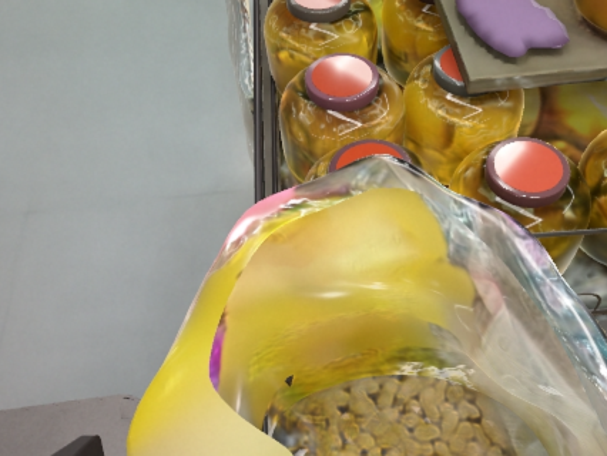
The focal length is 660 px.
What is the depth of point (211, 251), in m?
1.511
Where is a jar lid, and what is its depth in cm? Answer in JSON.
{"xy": [342, 93], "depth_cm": 62.6}
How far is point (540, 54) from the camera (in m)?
0.632
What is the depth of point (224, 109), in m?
1.787
